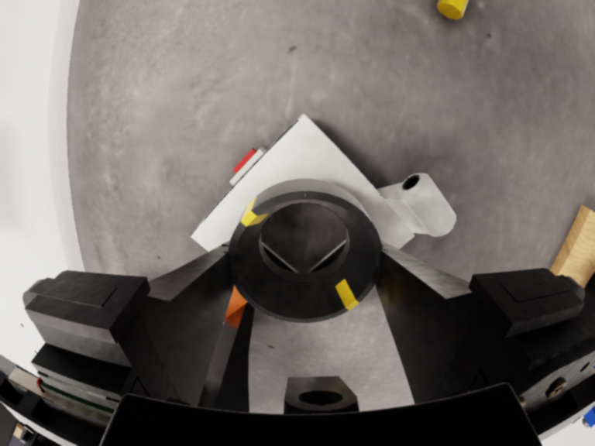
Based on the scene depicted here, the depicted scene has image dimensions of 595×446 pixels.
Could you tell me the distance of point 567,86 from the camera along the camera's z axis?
12.3cm

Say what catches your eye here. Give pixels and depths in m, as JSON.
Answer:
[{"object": "ring", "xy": [325, 284], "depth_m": 0.131}]

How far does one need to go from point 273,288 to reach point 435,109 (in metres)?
0.13

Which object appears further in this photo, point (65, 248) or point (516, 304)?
point (65, 248)

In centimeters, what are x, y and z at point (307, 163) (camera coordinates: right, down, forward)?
(0.5, -2.6, 12.1)

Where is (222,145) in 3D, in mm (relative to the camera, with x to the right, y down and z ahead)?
(-41, -43, 148)

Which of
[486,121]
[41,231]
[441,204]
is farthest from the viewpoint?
[41,231]

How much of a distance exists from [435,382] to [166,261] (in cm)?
17.2

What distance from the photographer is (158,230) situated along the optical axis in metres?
0.17

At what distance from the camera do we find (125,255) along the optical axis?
17.7cm

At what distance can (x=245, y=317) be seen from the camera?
152 mm

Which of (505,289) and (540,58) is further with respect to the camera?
(540,58)

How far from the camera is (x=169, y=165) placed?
152 millimetres

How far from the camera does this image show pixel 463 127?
142 mm

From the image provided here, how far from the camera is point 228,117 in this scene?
14.1 centimetres

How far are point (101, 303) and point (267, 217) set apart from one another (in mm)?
81

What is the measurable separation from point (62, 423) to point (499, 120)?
237mm

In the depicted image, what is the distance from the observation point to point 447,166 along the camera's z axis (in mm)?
153
